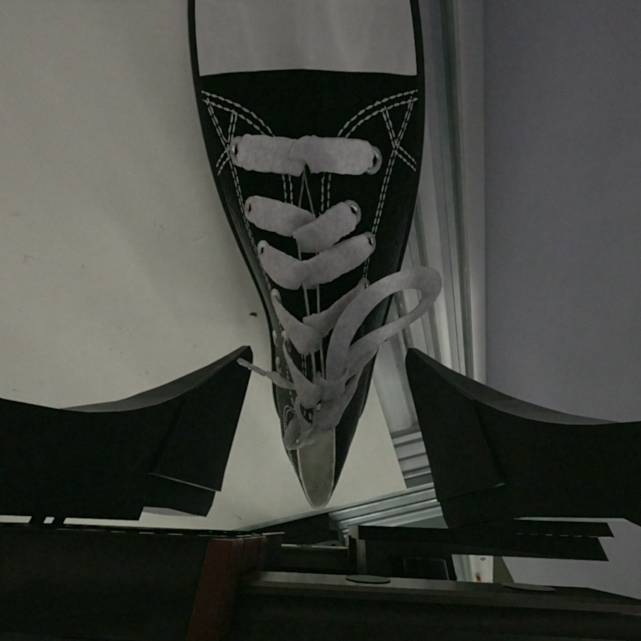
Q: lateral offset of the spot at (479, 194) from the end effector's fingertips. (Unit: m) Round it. right by 0.10m
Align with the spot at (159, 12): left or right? left
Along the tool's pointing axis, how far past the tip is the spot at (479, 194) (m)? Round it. 0.10m
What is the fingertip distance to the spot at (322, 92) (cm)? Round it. 11cm
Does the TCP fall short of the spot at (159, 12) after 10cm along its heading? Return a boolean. false
